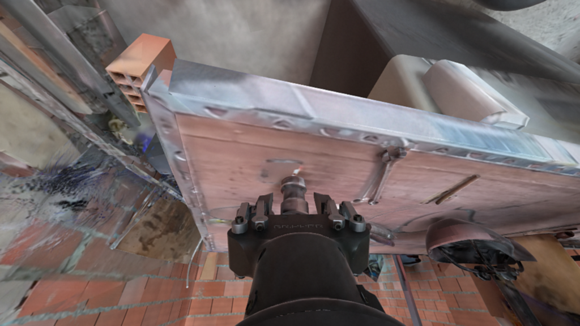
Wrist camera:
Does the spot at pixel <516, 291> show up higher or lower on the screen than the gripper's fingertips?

lower

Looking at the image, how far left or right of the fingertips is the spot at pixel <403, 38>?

right: 25.7 centimeters

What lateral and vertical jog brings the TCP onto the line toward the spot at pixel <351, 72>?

right: 17.2 centimeters / up: 25.3 centimeters

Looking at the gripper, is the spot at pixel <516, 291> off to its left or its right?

right

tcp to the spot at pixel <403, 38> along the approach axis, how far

21.4 centimeters

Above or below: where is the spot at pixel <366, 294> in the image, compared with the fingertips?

below

